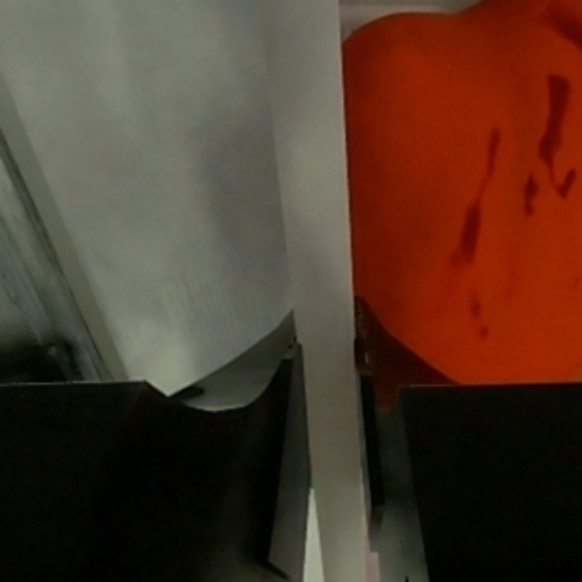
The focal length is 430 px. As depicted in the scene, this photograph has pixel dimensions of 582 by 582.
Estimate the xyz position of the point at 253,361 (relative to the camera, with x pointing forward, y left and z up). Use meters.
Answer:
(0.091, 0.006, -0.013)

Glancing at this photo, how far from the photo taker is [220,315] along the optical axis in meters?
0.267

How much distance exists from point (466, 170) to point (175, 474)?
133 millimetres

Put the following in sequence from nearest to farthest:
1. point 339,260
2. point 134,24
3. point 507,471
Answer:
point 507,471, point 339,260, point 134,24

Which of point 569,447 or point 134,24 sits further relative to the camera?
point 134,24

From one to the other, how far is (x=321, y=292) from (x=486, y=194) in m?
0.093

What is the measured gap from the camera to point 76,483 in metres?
0.031

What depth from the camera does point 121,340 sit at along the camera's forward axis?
0.257m

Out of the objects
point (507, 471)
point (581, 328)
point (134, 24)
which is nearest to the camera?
point (507, 471)

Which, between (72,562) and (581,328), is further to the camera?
(581,328)

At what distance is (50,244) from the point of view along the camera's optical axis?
0.238 m

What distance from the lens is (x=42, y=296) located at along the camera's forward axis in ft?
0.758

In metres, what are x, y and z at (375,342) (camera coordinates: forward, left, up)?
(0.097, -0.020, -0.011)

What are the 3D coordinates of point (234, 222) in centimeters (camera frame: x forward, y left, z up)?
(23.9, 2.8, 4.0)

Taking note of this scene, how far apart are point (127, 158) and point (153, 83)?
37 mm

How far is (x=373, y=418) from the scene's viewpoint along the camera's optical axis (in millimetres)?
76

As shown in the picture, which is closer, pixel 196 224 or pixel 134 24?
pixel 134 24

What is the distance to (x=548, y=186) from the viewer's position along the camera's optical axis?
0.528 ft

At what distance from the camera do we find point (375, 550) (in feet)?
0.367

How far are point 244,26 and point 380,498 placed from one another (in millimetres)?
199

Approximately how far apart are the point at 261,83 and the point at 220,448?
193 millimetres

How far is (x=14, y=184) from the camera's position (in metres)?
0.203

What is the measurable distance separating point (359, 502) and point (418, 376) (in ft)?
0.220
